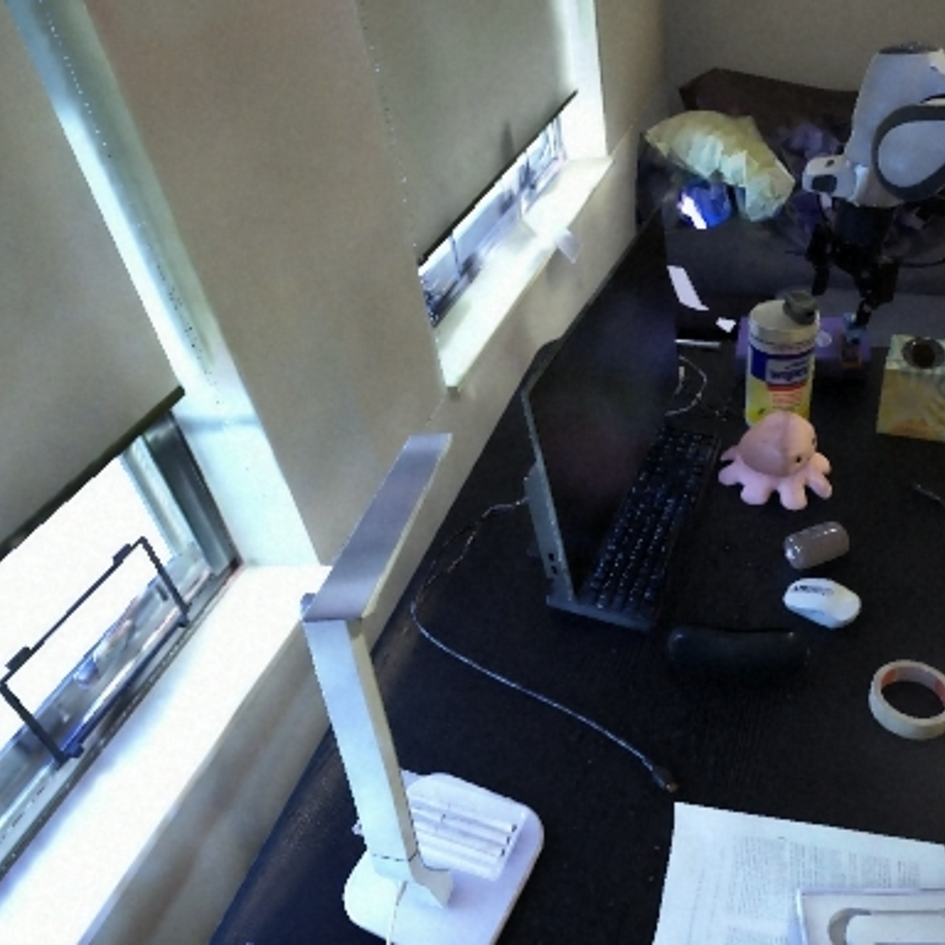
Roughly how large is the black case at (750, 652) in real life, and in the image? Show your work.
Actual size ≈ 16.1 cm
Edges: (669, 648), (806, 656)
Apparent size = √((806 − 669)² + (656 − 648)²) = 137 px
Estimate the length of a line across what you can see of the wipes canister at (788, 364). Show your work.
Actual size ≈ 10.5 cm
Edges: (748, 363), (814, 366)
Apparent size = √((814 − 748)² + (366 − 363)²) = 66 px
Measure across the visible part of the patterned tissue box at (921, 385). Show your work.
Actual size ≈ 16.9 cm
Edges: (914, 437), (928, 337)
Apparent size = √((928 − 914)² + (437 − 337)²) = 101 px
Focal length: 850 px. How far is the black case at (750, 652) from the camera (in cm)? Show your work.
Distance = focal length × actual size / apparent size = 850 × 16.1 / 137 = 99.9 cm
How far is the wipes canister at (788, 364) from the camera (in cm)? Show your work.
Distance = focal length × actual size / apparent size = 850 × 10.5 / 66 = 135.2 cm
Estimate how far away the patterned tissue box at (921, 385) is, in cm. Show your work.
Distance = focal length × actual size / apparent size = 850 × 16.9 / 101 = 142.2 cm
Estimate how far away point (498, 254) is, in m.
2.050
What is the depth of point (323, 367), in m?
1.211
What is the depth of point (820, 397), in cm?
154.5
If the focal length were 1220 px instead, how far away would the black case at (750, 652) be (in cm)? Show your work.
Distance = focal length × actual size / apparent size = 1220 × 16.1 / 137 = 143.4 cm
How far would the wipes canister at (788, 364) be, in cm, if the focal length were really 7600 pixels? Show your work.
Distance = focal length × actual size / apparent size = 7600 × 10.5 / 66 = 1209.1 cm
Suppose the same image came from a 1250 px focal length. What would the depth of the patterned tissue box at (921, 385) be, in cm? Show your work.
Distance = focal length × actual size / apparent size = 1250 × 16.9 / 101 = 209.2 cm
